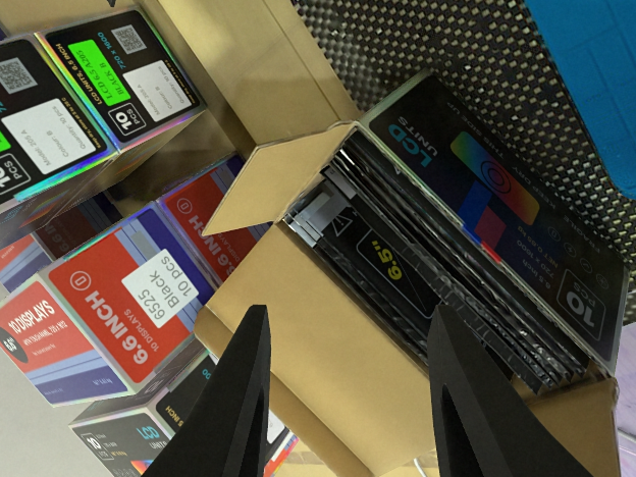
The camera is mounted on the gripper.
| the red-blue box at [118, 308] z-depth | 332 millimetres |
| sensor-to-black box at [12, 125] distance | 321 millimetres |
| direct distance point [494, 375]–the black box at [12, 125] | 338 millimetres |
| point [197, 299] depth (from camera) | 372 millimetres |
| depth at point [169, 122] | 400 millimetres |
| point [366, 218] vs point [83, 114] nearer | Point [366, 218] |
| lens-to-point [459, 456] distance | 93 millimetres |
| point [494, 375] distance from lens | 80 millimetres |
